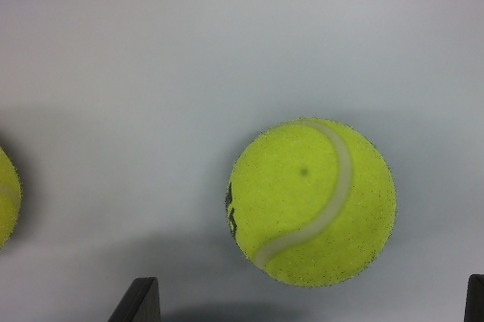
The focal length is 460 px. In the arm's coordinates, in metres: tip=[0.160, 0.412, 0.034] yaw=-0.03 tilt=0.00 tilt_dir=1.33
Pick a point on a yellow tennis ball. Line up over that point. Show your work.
Yellow tennis ball: at (317, 214)
Spot straight below the gripper: (305, 262)
Gap right in the picture ≈ 0.003 m
Gap up in the picture ≈ 0.018 m
Picture right, in the arm's axes = (cos(yaw), sin(yaw)) = (cos(-0.03), sin(-0.03)) = (1.000, -0.030)
Picture up, in the arm's axes = (-sin(yaw), cos(yaw)) = (0.030, 1.000)
Move = gap right × picture right + gap up × picture up = 0.003 × (1.000, -0.030) + 0.018 × (0.030, 1.000) = (0.004, 0.018) m
New position = tip + move = (0.160, 0.412) + (0.004, 0.018) = (0.164, 0.430) m
Distance to move = √(0.004² + 0.018²) = 0.018 m
Lined up already (within 0.02 m)? 0.018 < 0.02, so yes
